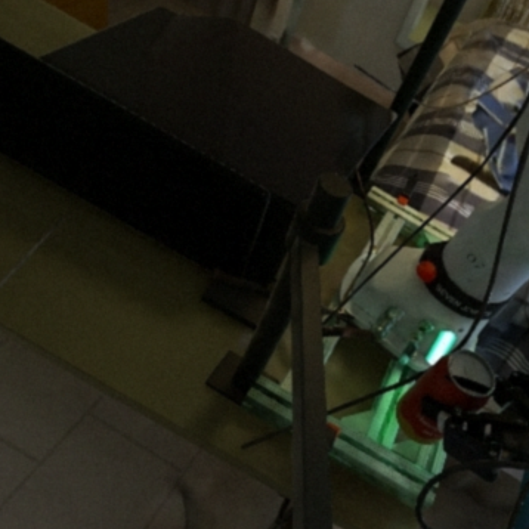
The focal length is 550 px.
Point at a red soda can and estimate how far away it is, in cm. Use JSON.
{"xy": [470, 392], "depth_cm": 53.5}
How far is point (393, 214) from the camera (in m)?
0.995
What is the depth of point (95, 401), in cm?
145.0
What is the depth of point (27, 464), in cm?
130.7
